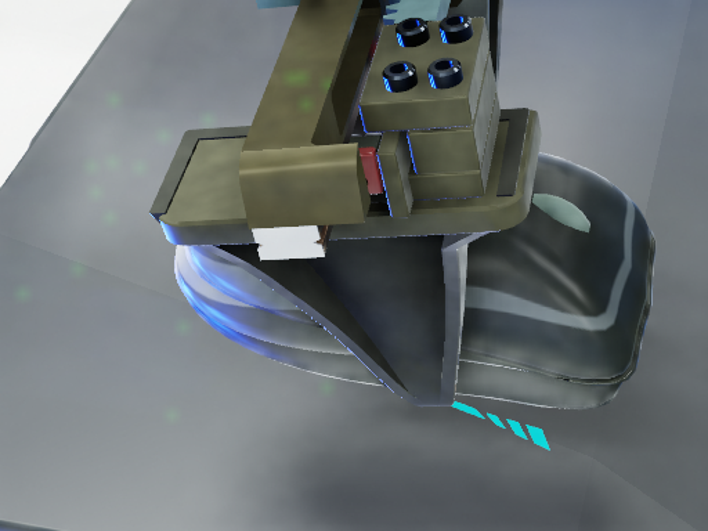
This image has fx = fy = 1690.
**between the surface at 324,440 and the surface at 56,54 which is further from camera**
surface at 56,54

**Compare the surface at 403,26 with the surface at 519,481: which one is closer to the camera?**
surface at 403,26

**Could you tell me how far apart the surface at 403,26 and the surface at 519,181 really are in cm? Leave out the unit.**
3.1

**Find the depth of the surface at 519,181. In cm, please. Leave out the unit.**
26.2

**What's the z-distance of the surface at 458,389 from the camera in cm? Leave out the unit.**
33.4

